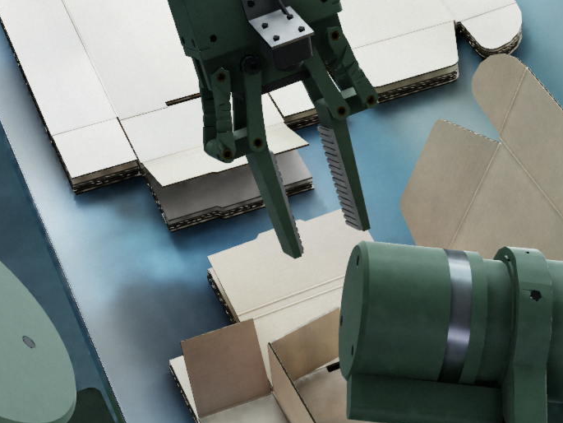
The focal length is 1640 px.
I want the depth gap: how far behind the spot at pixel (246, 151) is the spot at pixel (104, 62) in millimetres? 279 mm
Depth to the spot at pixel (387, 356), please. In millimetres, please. 614 mm
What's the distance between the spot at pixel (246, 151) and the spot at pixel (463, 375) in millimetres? 386 mm
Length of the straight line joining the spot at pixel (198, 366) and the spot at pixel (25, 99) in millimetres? 328 mm
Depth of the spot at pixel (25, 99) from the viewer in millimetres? 1258 mm
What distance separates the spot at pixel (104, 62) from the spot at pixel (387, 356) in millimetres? 693 mm
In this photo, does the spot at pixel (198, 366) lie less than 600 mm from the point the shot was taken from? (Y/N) N
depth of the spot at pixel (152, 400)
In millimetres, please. 1061 mm
